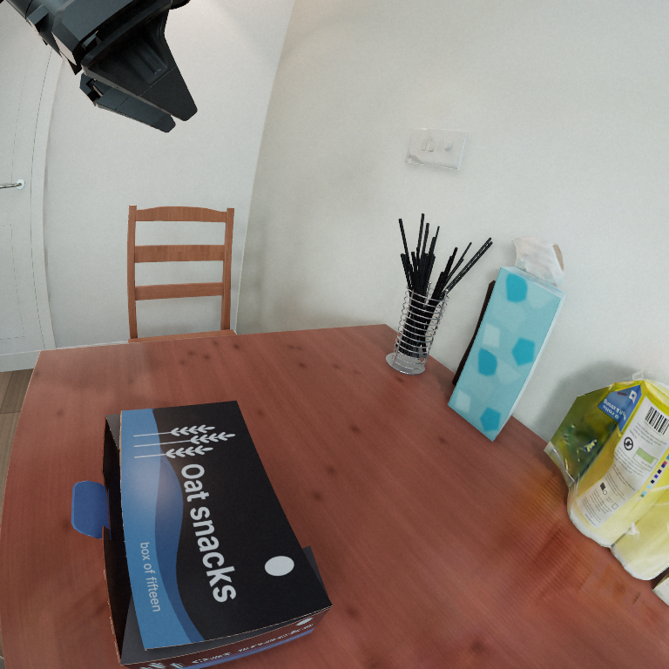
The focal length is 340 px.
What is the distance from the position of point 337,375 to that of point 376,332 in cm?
24.4

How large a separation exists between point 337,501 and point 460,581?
165mm

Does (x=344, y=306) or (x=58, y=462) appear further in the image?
(x=344, y=306)

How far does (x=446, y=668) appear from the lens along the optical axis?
177 millimetres

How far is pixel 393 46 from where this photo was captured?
2.391 feet

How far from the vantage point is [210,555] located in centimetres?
17.9

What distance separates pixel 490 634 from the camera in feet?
0.676

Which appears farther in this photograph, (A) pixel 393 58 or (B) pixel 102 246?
(B) pixel 102 246

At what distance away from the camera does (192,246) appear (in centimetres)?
114.6

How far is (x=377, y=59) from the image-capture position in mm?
791

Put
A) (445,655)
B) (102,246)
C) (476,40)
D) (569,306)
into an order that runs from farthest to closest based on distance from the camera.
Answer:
(102,246) → (476,40) → (569,306) → (445,655)

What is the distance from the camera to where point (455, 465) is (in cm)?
43.2

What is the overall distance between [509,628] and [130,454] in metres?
0.392

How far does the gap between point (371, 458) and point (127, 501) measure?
30.6 cm

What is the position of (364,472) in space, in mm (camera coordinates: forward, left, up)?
(396, -38, -172)

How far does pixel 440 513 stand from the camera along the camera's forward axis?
35.0 centimetres

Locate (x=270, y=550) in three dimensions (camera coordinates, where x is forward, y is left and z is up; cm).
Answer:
(19.5, 4.4, -14.8)
